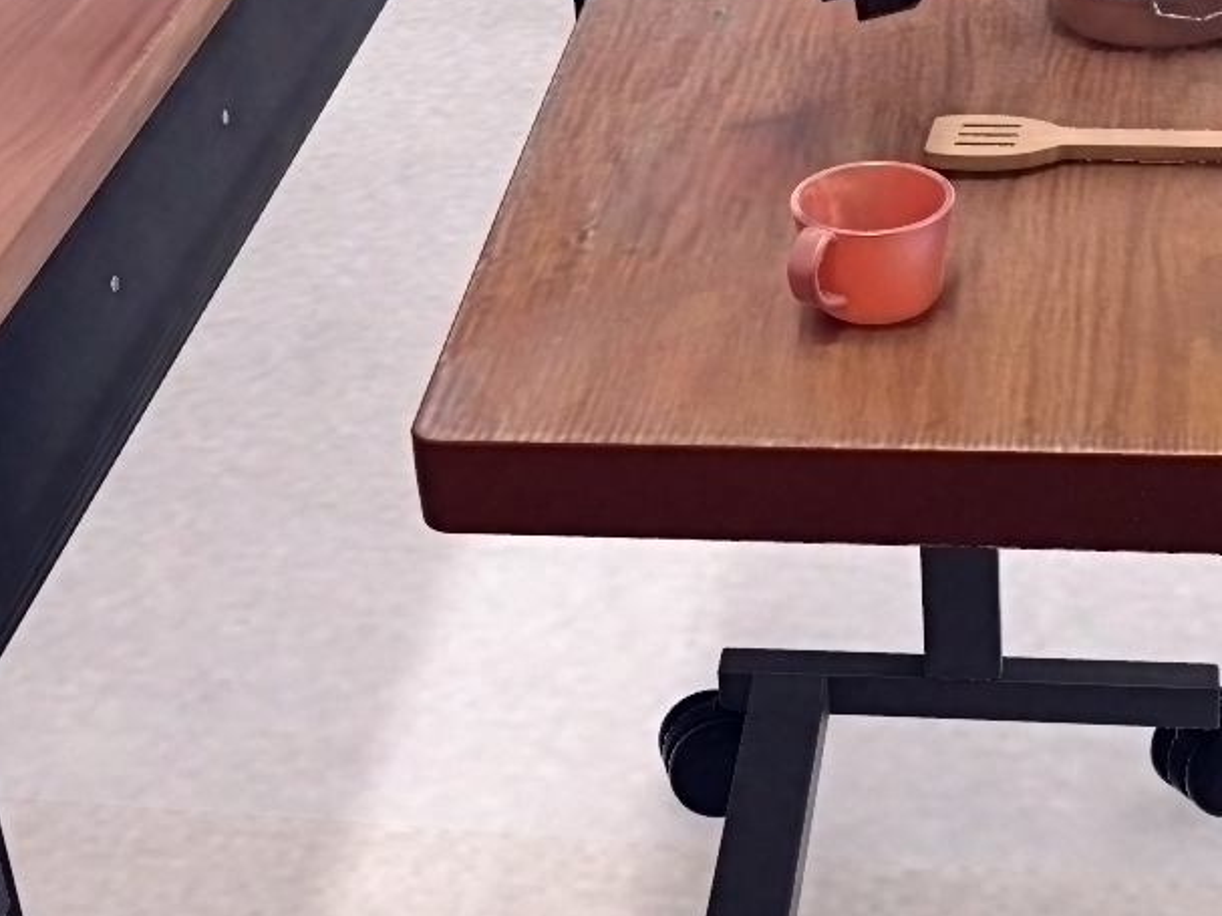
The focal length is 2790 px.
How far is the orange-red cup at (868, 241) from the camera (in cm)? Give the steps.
Real span ≈ 5.6 cm
Opposite edges: (797, 237), (945, 246)
Span in pixels = sqrt((945 - 797)^2 + (246 - 237)^2) = 148 px
Depth = focal length * real span / span in pixels = 2790 * 5.6 / 148 = 105.6 cm
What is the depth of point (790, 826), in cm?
174.5
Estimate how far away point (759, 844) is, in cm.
173.3
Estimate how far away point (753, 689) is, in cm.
187.3
